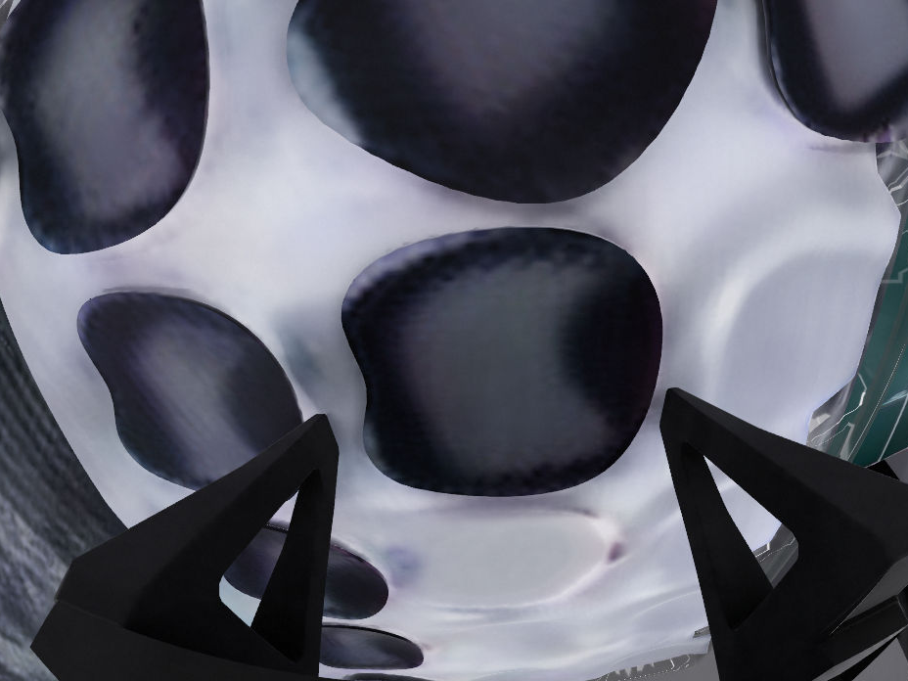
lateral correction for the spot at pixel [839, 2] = right
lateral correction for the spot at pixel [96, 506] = left
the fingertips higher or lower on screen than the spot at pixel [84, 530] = higher
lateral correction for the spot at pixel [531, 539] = right
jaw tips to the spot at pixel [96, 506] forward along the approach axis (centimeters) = 3.5
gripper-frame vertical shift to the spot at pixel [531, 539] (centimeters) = down: 6.9
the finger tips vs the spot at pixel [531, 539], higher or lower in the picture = higher
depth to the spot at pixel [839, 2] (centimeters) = 6.4
